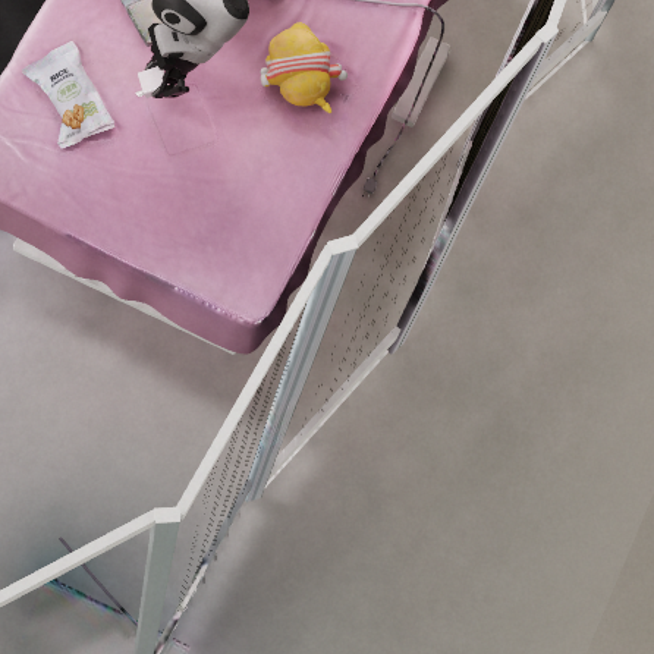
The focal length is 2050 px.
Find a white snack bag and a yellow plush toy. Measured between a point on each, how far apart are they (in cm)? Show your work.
White snack bag: at (54, 75), depth: about 423.5 cm
Yellow plush toy: at (298, 59), depth: about 427.0 cm
Difference across the image: about 50.1 cm
Depth difference = 427.0 - 423.5 = 3.5 cm
Distance = sqrt(difference across the image^2 + depth difference^2) = sqrt(50.1^2 + 3.5^2) = 50.2 cm
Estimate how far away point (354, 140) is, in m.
4.354
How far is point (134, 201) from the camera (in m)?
4.231
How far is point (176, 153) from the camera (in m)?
4.274
